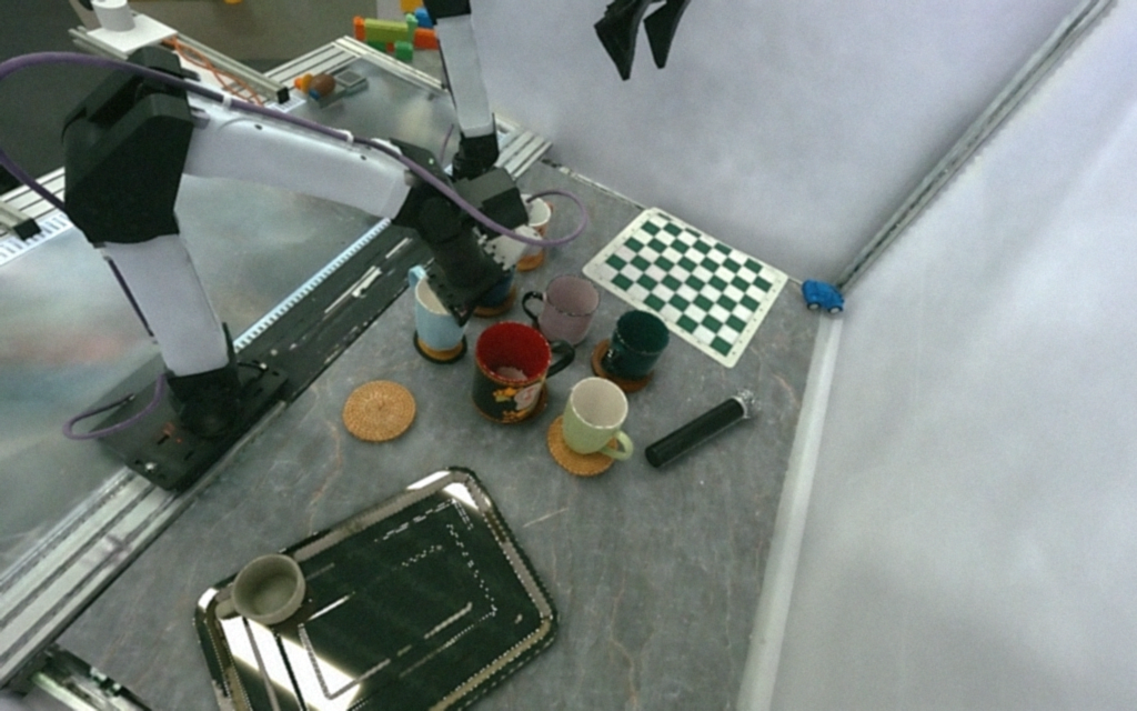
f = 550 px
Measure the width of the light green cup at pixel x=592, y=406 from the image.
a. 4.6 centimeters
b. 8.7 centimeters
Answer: b
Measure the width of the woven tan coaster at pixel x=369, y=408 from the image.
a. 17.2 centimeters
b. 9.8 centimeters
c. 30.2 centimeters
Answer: b
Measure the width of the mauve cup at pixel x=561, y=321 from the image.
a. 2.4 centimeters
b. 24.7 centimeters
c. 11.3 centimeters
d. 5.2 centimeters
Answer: c
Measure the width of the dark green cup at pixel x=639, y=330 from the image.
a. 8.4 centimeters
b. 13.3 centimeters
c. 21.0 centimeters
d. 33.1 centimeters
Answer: a
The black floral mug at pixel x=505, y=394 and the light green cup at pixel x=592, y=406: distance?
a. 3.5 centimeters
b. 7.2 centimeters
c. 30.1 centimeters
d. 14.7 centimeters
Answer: d
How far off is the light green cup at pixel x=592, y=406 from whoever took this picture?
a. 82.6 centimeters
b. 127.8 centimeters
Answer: a
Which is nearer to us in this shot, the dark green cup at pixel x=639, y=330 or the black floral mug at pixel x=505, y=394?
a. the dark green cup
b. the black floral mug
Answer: b
